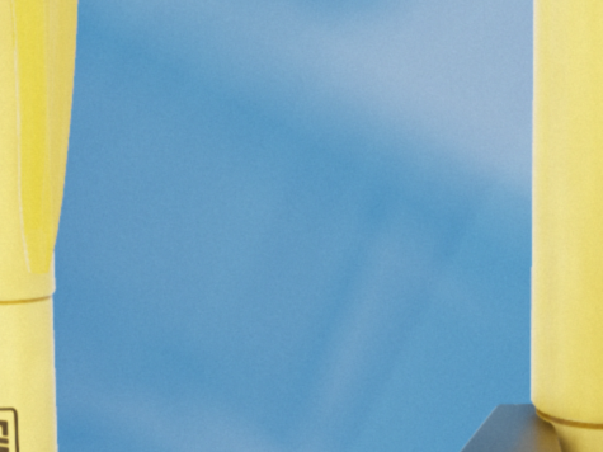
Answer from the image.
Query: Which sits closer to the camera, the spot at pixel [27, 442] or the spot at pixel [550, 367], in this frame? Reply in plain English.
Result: Going with the spot at pixel [550, 367].
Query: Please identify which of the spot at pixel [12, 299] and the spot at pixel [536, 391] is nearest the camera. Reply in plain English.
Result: It looks like the spot at pixel [536, 391] is nearer.
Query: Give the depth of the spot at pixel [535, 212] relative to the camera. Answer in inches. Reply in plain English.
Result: Roughly 4.0 inches from the viewpoint.
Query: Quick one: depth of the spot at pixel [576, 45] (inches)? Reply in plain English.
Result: It's 3.8 inches away.
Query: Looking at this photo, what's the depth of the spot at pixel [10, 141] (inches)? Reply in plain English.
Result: About 6.6 inches from the camera.
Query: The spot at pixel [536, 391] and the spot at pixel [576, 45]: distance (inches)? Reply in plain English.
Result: Approximately 0.9 inches.
